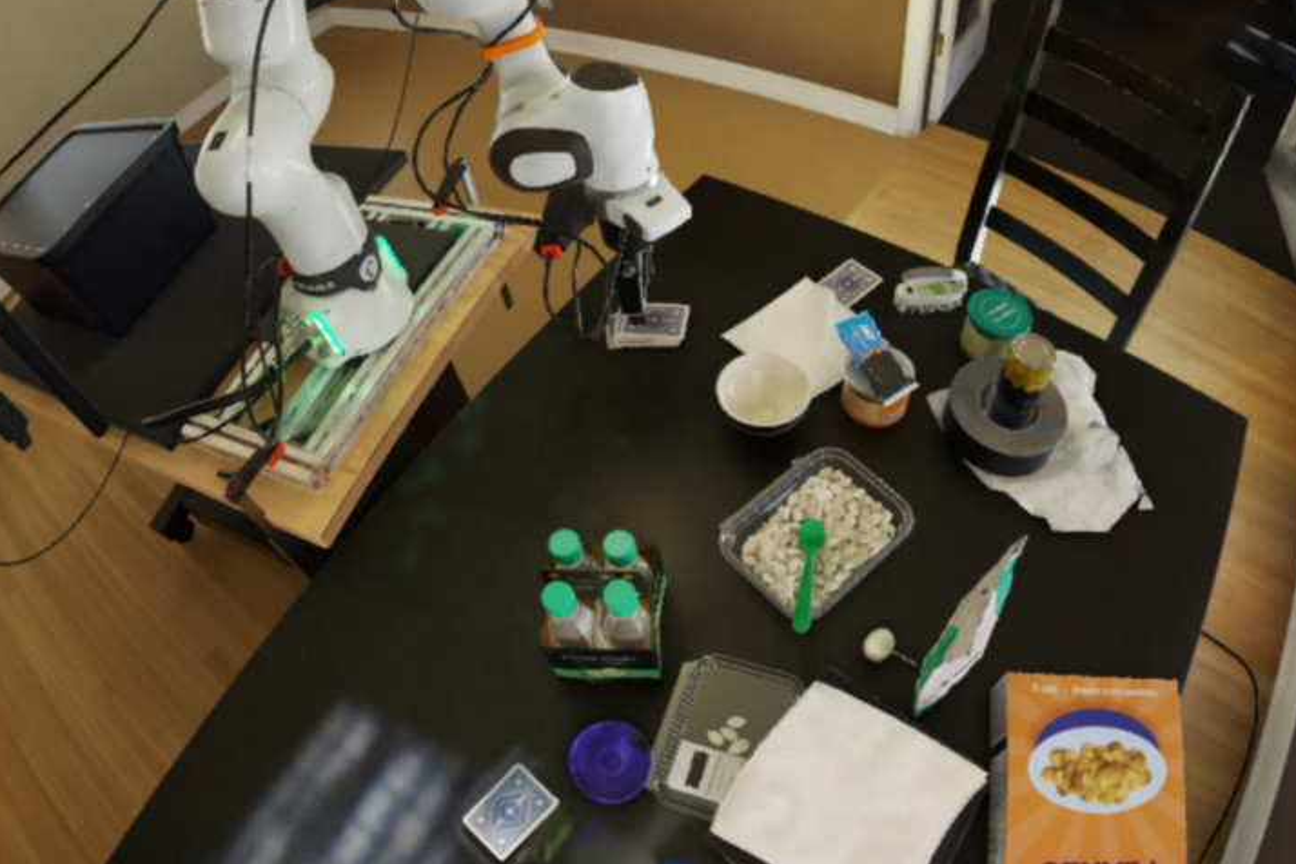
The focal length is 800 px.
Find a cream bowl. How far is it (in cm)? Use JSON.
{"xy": [741, 391], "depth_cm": 97.8}
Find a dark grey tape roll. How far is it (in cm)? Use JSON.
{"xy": [1017, 458], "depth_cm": 88.4}
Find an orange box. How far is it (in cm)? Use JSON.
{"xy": [1106, 810], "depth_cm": 67.0}
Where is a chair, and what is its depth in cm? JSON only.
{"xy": [1155, 269], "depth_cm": 115.5}
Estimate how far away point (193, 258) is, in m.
1.181
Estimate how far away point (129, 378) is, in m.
1.052
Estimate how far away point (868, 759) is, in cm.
69.1
